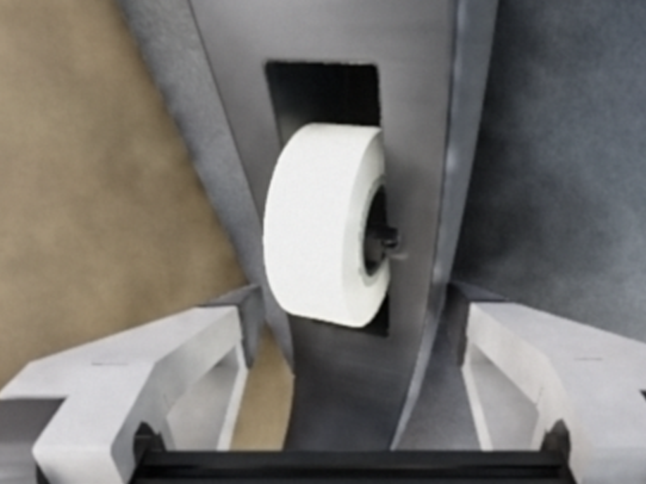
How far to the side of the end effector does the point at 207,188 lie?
2.3 inches to the left.

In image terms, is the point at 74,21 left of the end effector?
Yes.

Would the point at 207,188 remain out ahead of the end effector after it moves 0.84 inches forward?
Yes.

